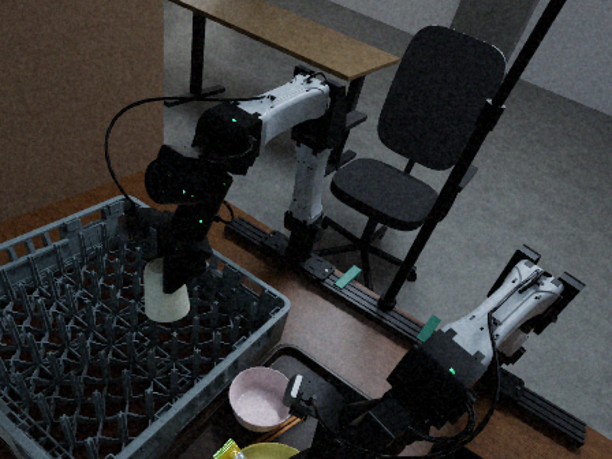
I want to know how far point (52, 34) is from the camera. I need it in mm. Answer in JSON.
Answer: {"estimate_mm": 934}
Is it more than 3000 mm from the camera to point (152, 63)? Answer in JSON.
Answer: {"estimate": false}
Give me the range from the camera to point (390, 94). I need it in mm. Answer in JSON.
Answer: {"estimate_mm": 2195}
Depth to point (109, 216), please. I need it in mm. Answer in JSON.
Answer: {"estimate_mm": 996}
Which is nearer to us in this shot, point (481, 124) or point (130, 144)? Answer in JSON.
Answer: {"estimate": "point (481, 124)"}
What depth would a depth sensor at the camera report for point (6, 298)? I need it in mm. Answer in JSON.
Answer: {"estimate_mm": 820}
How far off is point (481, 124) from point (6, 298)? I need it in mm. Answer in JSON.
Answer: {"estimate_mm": 935}
